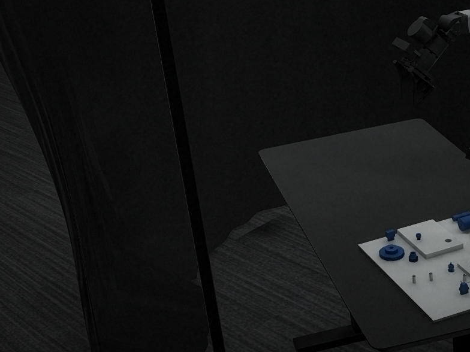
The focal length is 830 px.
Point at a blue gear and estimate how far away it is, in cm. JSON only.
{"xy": [387, 255], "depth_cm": 207.7}
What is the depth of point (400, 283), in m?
1.97
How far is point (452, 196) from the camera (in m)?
2.36
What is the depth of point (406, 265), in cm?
204.2
